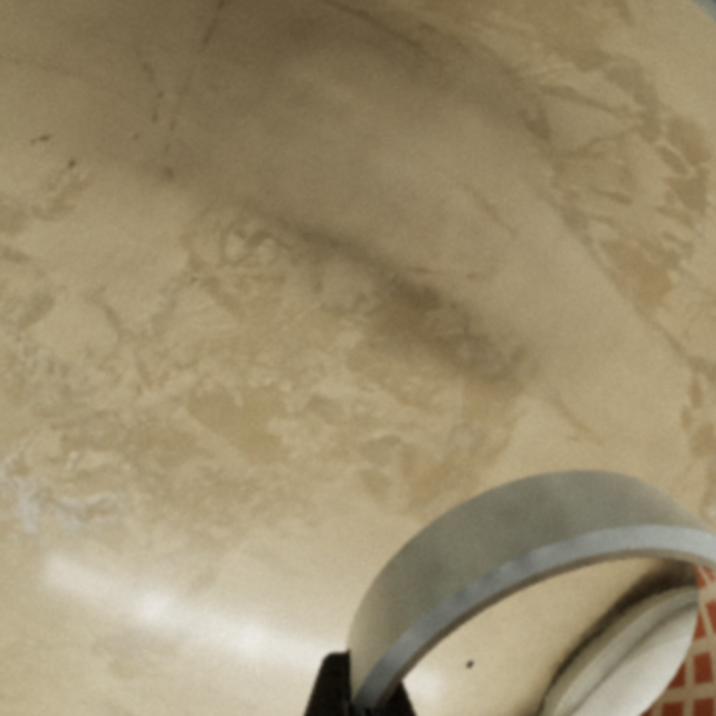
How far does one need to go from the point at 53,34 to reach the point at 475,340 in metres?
0.207

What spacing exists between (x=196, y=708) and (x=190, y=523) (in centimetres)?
9.5

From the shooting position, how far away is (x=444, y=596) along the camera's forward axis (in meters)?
0.068

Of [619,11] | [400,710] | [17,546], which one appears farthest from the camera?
[619,11]

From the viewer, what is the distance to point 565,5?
196 mm

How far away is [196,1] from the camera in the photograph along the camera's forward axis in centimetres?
17.3

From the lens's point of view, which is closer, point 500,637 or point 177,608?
point 177,608

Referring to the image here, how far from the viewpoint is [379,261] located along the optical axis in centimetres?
19.4

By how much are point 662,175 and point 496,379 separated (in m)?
0.126

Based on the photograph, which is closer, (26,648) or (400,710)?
(400,710)

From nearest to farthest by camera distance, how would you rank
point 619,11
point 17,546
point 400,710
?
point 400,710 → point 17,546 → point 619,11

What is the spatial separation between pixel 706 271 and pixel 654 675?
0.192 meters

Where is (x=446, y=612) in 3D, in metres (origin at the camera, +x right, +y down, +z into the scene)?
(0.013, 0.035, 0.068)

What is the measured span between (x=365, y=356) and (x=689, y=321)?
0.154 m

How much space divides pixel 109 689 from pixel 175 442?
125 mm

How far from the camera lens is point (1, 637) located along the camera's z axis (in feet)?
0.594

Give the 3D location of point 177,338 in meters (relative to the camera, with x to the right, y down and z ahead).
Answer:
(-0.063, -0.008, 0.185)

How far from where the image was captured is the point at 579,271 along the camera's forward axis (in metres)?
0.207

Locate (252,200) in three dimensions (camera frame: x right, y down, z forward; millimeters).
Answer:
(-36, -57, 185)

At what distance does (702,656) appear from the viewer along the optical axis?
8.9 cm

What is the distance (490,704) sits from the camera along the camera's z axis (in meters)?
0.224

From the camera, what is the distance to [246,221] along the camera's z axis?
0.607 ft
